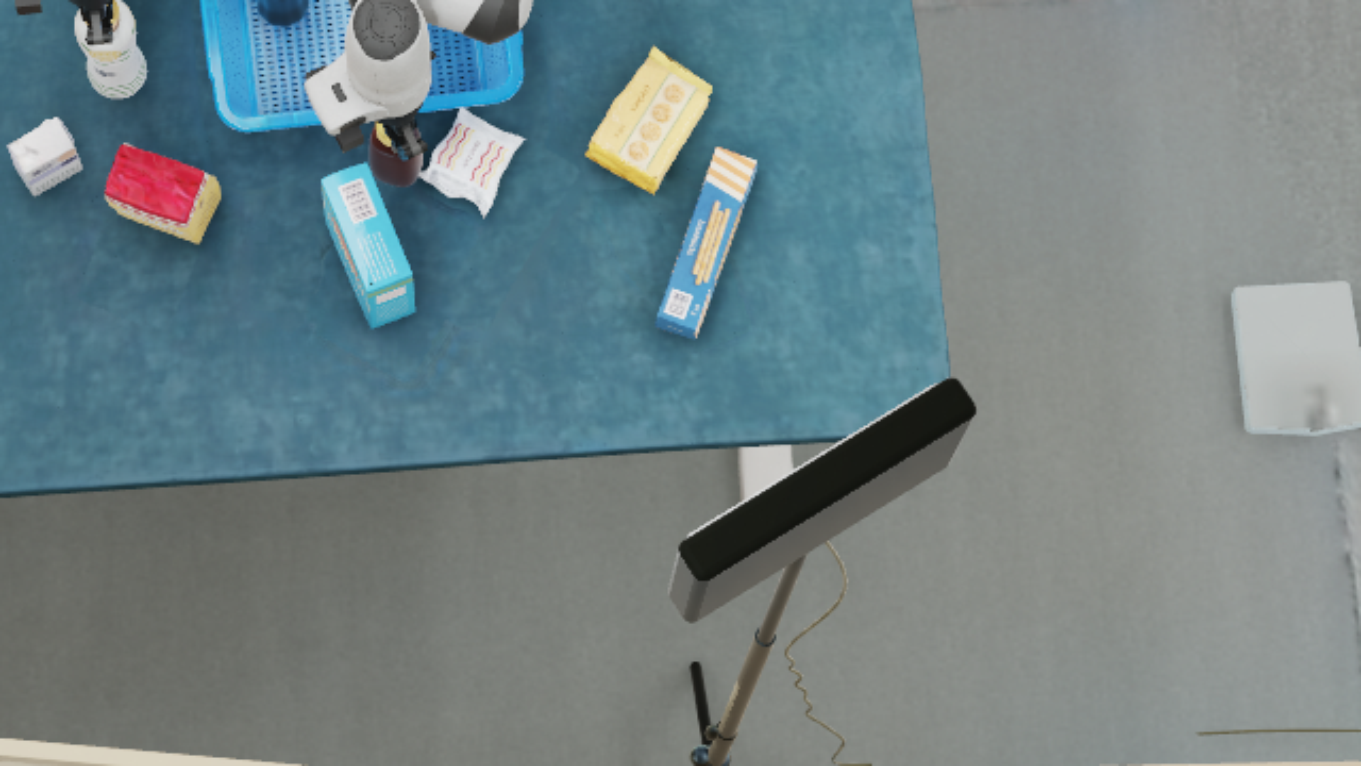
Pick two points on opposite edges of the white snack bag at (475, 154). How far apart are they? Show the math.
Physical span: about 9.6 cm
Opposite edges: (450, 197), (493, 127)
Span in the image = sqrt((493 - 450)^2 + (197 - 127)^2) = 82 px
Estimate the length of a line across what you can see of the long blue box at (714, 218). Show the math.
Physical span: about 22.0 cm
Opposite edges: (674, 333), (737, 155)
Span in the image = sqrt((737 - 674)^2 + (333 - 155)^2) = 189 px
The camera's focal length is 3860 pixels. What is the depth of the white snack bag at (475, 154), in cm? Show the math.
Depth = focal length * physical span / span in the image = 3860 * 9.6 / 82 = 451.9 cm
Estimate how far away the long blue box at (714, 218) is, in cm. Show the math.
Depth = focal length * physical span / span in the image = 3860 * 22.0 / 189 = 449.3 cm
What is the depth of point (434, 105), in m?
4.36
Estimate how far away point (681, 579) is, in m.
3.26
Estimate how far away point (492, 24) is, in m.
3.98
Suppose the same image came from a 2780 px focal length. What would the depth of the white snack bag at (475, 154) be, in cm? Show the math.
Depth = focal length * physical span / span in the image = 2780 * 9.6 / 82 = 325.5 cm
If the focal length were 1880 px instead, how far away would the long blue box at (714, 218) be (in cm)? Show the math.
Depth = focal length * physical span / span in the image = 1880 * 22.0 / 189 = 218.8 cm
